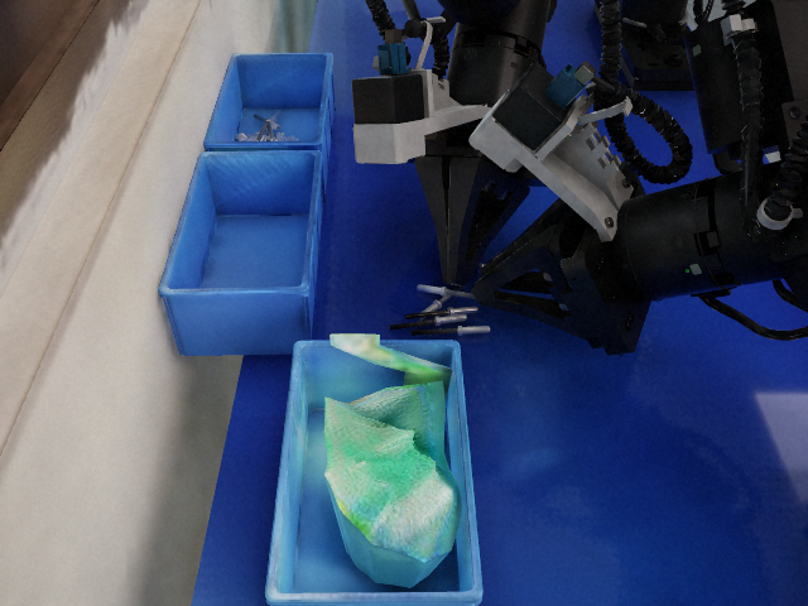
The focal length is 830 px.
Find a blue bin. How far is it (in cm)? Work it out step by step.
Pixel: (244, 263)
Edge pixels: (169, 253), (319, 253)
Apparent span = 319 - 169 = 150 px
Physical span ≈ 9.5 cm
Distance from the camera = focal length * physical span / apparent span = 830 * 9.5 / 150 = 52.6 cm
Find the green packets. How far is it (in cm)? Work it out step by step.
Pixel: (388, 465)
Edge pixels: (377, 391), (409, 588)
Apparent span = sqrt((409 - 377)^2 + (588 - 391)^2) = 200 px
Physical span ≈ 9.2 cm
Distance from the camera = focal length * physical span / apparent span = 830 * 9.2 / 200 = 38.2 cm
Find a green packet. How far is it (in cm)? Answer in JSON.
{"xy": [356, 347], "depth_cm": 40.7}
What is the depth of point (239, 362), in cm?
71.3
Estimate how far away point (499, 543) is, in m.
0.400
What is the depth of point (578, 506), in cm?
41.6
